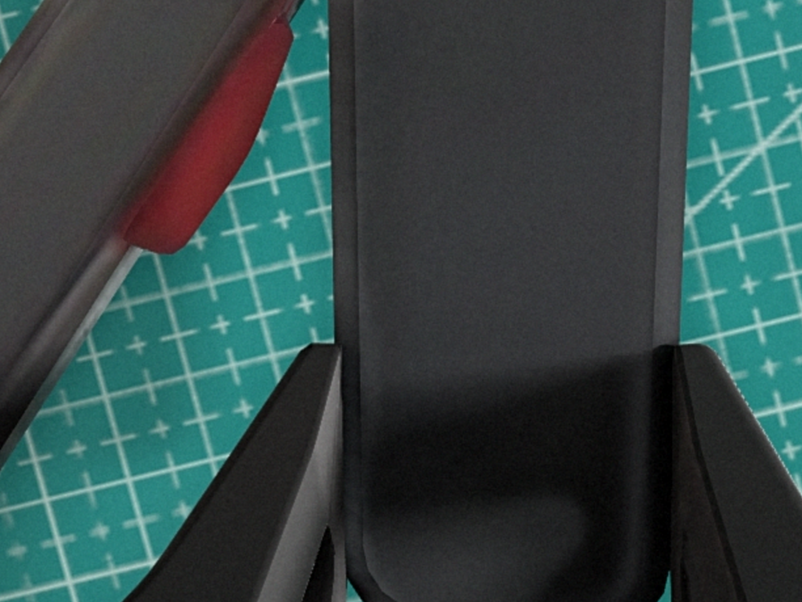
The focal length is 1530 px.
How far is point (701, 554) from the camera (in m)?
0.110
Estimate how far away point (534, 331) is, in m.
0.126
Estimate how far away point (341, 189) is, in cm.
12.6
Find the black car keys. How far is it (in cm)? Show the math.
Location: (560, 487)
Edge pixels: (333, 242), (682, 256)
Apparent span = √((682 - 333)² + (256 - 242)²) = 349 px
Real span ≈ 2.9 cm
Distance = focal length · real span / apparent span = 1530 · 2.9 / 349 = 12.7 cm
